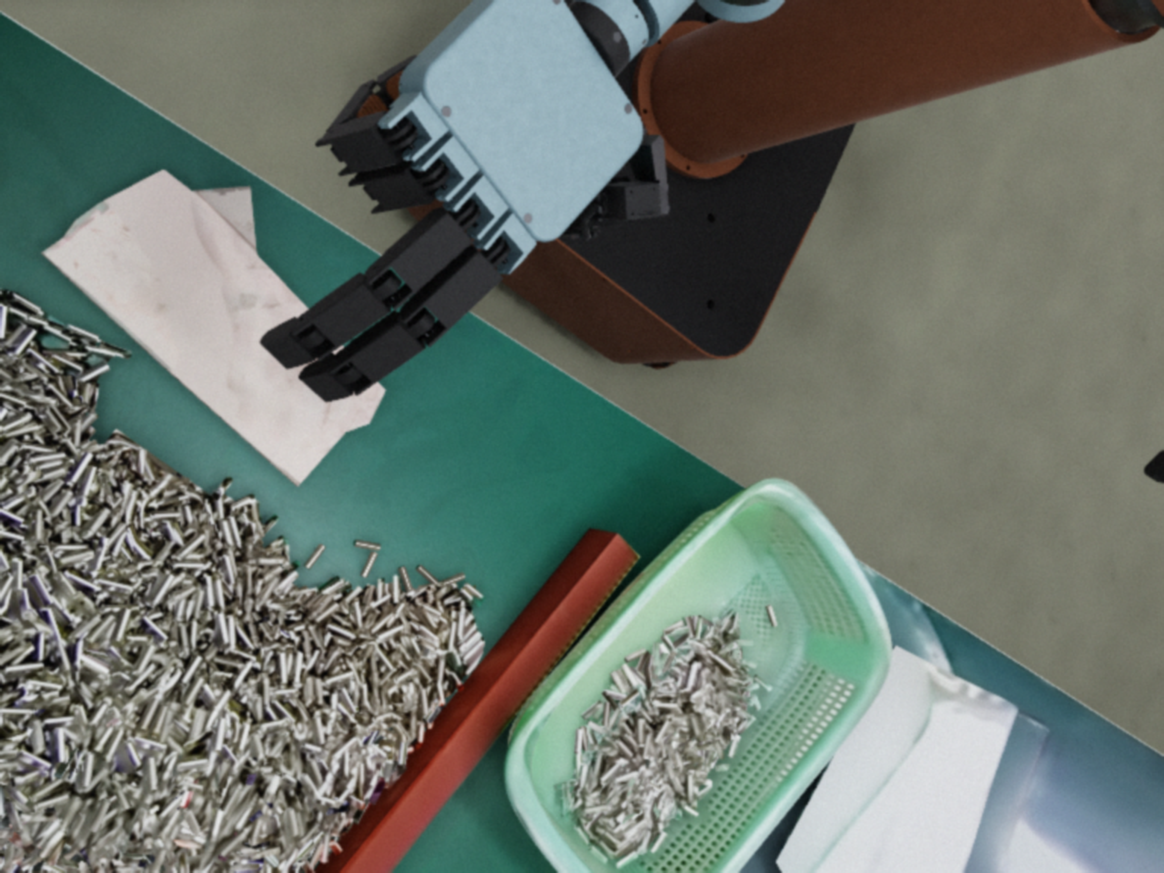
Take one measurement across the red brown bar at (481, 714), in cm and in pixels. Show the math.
Physical size: about 4.1 cm
Edge pixels: (456, 694), (502, 731)
Apparent size = sqrt((502 - 456)^2 + (731 - 694)^2) = 59 px
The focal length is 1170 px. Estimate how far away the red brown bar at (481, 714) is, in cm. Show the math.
Distance = focal length * physical size / apparent size = 1170 * 4.1 / 59 = 81.3 cm
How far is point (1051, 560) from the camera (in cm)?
228.2
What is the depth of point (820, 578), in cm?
88.3
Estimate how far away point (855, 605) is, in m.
0.88
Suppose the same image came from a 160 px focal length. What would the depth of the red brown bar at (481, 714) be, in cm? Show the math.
Distance = focal length * physical size / apparent size = 160 * 4.1 / 59 = 11.1 cm
